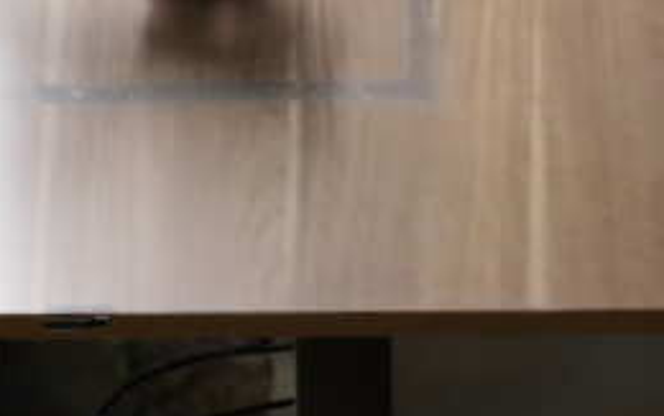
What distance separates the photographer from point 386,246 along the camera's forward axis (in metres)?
4.305

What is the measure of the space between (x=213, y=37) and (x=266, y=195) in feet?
0.558

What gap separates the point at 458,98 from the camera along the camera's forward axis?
14.480 ft

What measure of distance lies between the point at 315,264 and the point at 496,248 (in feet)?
0.411

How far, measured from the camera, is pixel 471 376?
542.3 cm

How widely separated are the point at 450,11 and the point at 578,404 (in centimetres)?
97.6

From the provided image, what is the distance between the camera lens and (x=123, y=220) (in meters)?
4.326

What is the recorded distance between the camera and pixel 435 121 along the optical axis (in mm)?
4396

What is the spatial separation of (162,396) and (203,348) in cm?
6.8

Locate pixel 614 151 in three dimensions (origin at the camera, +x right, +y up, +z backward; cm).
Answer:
(19.7, 3.9, -437.1)

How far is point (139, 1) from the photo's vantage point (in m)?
4.493

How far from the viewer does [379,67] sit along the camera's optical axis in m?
4.438

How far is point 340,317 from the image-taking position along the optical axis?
13.983ft

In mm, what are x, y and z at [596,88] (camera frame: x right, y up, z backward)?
(186, 85, -4419)

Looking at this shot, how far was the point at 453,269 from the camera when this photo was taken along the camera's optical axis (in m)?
4.287

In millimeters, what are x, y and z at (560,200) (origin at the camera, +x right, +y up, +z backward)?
(158, 5, -4336)
